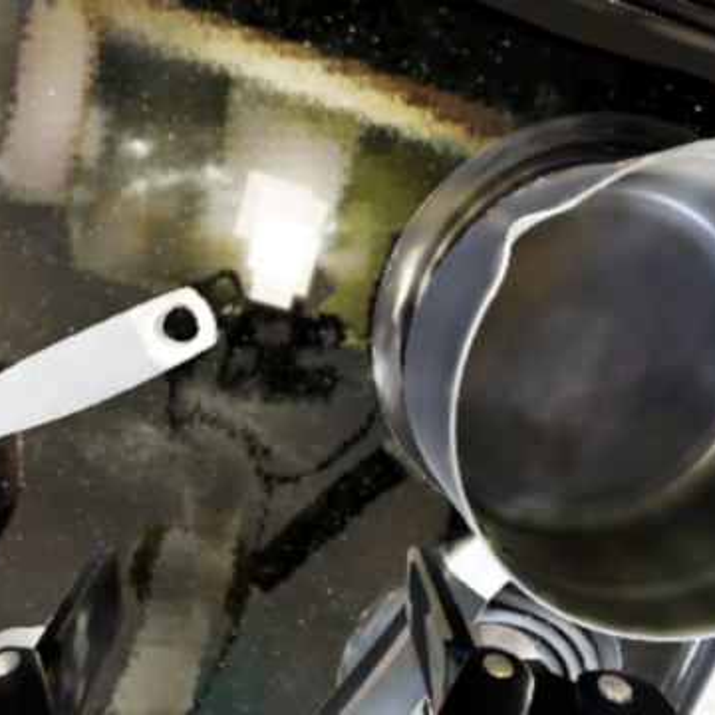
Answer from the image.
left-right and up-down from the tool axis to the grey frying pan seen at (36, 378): Left by 0.096m and up by 0.035m
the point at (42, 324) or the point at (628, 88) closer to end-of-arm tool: The point at (42, 324)
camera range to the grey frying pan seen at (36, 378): 0.215m
